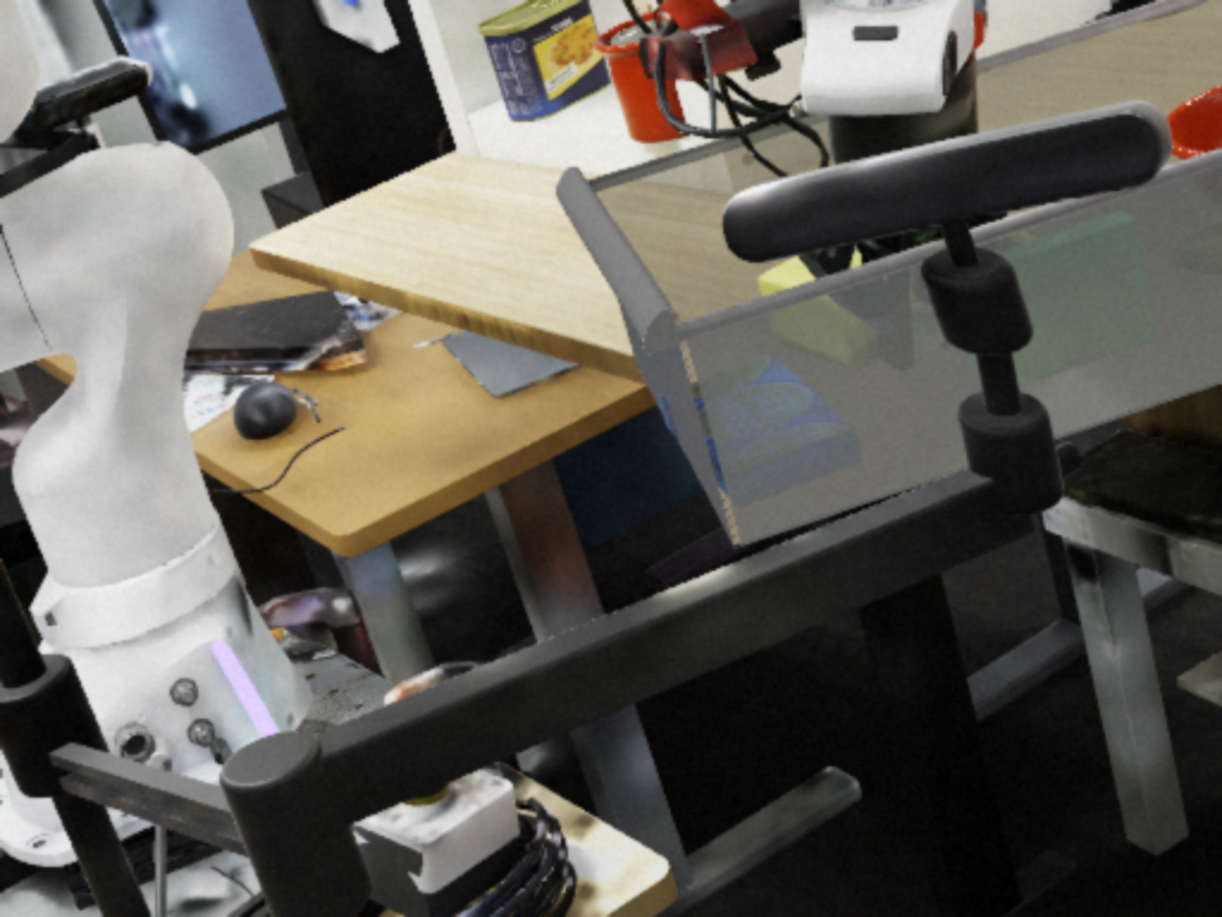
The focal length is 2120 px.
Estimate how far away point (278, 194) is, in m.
2.870
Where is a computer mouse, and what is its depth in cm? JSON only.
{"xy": [280, 409], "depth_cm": 225.2}
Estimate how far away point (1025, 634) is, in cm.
288.4
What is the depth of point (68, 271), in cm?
124.4
